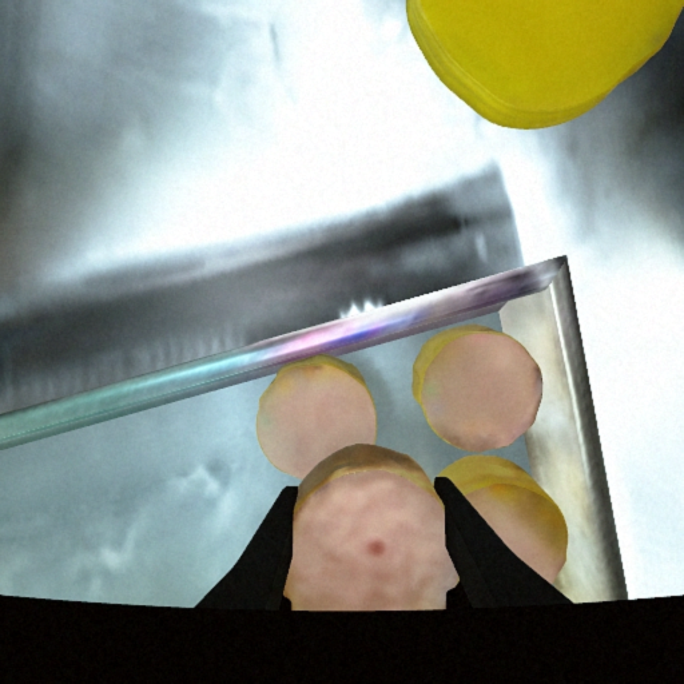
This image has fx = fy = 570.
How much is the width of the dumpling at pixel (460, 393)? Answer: Around 3.5 centimetres.
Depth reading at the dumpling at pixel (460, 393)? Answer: Around 16.5 centimetres.
